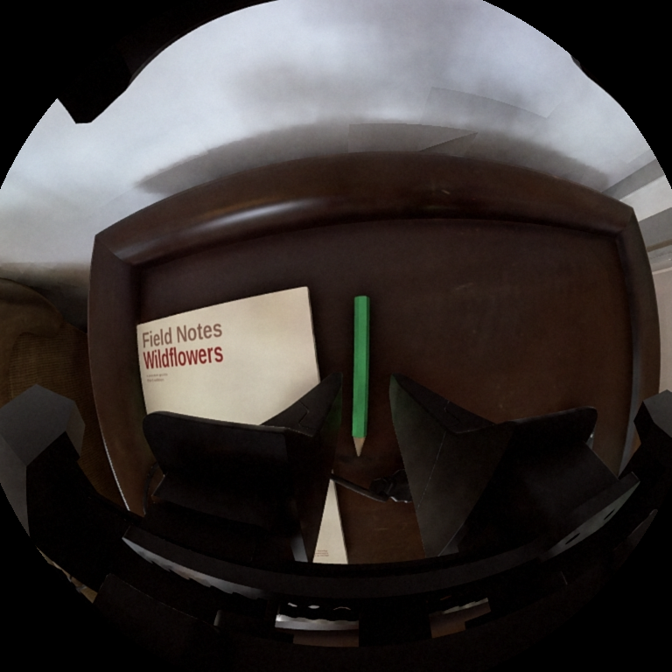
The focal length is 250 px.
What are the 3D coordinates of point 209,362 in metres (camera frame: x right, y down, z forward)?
(-0.073, 0.015, 0.132)

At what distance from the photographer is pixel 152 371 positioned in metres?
0.13

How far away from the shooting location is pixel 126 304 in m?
0.13

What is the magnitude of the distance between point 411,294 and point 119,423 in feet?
0.67

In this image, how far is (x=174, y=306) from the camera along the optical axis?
0.462ft

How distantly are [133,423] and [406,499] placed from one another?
0.18 meters

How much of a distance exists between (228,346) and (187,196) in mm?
93

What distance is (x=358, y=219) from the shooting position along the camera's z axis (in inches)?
5.34

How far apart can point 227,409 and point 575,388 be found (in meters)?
0.25

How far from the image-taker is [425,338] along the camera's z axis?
0.14 metres

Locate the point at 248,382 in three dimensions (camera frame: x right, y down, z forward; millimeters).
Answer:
(-48, 26, 131)

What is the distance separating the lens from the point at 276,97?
0.10 m

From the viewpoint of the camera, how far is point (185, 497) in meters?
0.03

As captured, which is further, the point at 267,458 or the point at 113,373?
the point at 113,373

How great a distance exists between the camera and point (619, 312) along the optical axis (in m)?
0.13

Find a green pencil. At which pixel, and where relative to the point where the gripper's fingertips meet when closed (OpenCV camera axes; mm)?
[360, 386], offset (-1, 5, 21)

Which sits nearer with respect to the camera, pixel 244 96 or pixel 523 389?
pixel 244 96

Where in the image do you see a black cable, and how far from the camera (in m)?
(399, 483), 0.116 m

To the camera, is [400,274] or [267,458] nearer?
[267,458]
